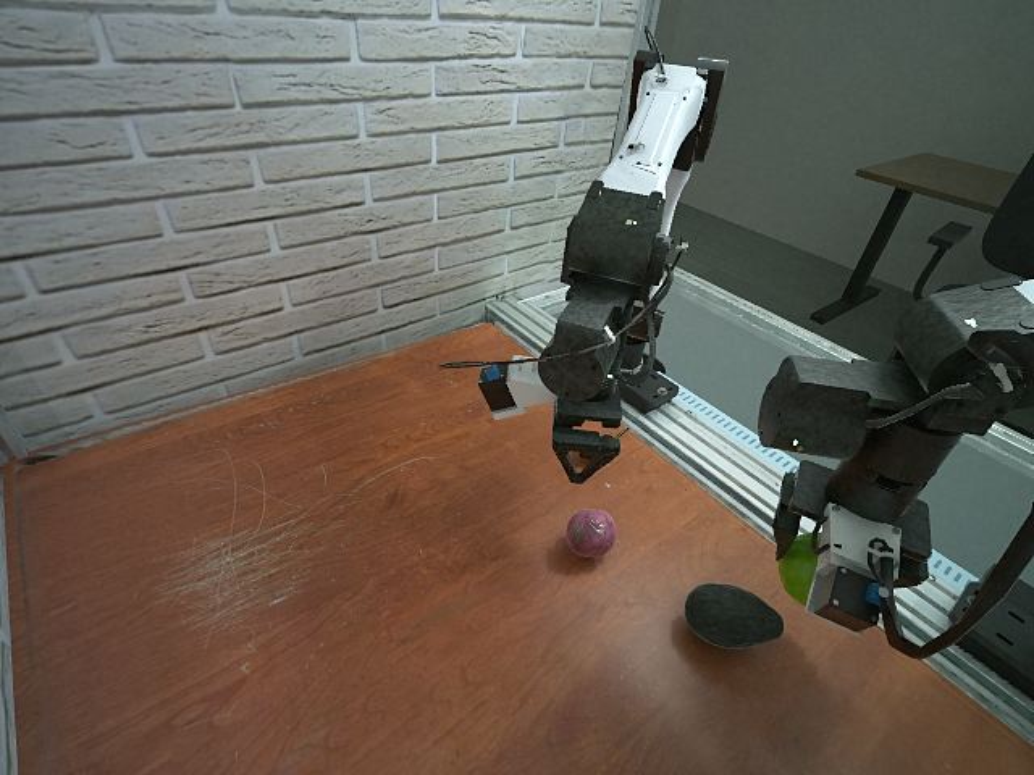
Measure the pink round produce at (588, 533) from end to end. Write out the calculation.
Physical size: about 5.6 cm
Edges: (565, 531), (616, 536)
Apparent size = sqrt((616 - 565)^2 + (536 - 531)^2) = 51 px
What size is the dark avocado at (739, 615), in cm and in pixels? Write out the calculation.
Physical size: about 8.8 cm
Edges: (685, 615), (780, 615)
Apparent size = 780 - 685 = 95 px
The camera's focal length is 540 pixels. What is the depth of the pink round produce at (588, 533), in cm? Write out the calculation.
Distance = focal length * physical size / apparent size = 540 * 5.6 / 51 = 59.3 cm
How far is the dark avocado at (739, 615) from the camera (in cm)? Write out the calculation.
Distance = focal length * physical size / apparent size = 540 * 8.8 / 95 = 50.0 cm
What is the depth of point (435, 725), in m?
0.467
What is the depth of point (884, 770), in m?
0.465
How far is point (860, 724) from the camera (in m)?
0.494
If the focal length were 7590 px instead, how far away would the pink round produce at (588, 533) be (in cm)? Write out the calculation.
Distance = focal length * physical size / apparent size = 7590 * 5.6 / 51 = 833.4 cm
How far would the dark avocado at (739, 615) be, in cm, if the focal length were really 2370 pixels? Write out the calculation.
Distance = focal length * physical size / apparent size = 2370 * 8.8 / 95 = 219.5 cm
